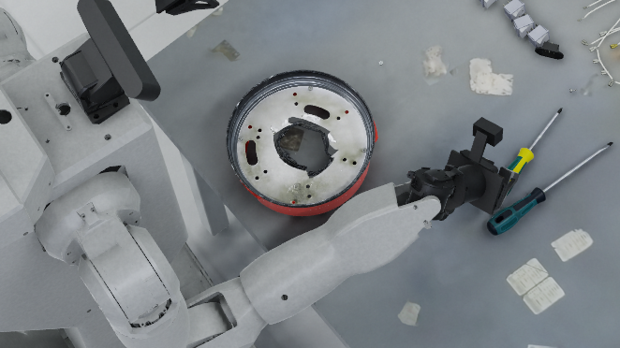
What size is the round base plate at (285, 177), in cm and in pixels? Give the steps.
Physical span: about 24.2 cm
Edges: (250, 88), (354, 193)
Span in pixels = sqrt((354 - 250)^2 + (193 - 88)^2) = 148 px
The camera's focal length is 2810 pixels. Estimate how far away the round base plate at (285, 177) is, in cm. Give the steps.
Distance = focal length * physical span / span in pixels = 2810 * 24.2 / 148 = 459.5 cm
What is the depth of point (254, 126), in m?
4.537
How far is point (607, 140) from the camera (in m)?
4.532
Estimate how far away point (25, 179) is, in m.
3.830
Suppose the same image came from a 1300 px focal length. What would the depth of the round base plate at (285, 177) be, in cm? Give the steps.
Distance = focal length * physical span / span in pixels = 1300 * 24.2 / 148 = 212.6 cm
